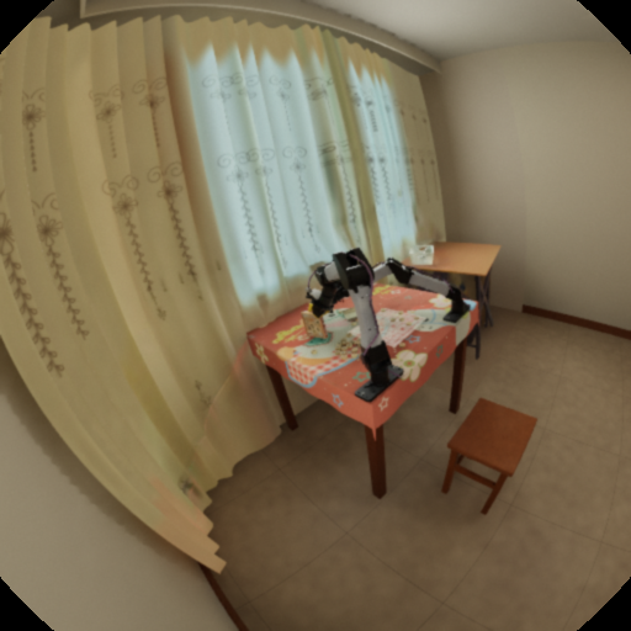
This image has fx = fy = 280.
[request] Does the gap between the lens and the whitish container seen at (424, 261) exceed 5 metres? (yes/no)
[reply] No.
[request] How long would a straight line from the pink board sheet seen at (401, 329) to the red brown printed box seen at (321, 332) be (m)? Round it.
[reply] 0.4 metres.
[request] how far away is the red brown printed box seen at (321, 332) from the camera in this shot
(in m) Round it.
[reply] 1.3 metres.
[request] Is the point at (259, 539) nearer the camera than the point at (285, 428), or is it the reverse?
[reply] The point at (259, 539).
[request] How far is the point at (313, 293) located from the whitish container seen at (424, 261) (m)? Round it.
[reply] 1.3 metres.
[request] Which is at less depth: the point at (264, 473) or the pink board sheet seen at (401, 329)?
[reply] The pink board sheet seen at (401, 329).
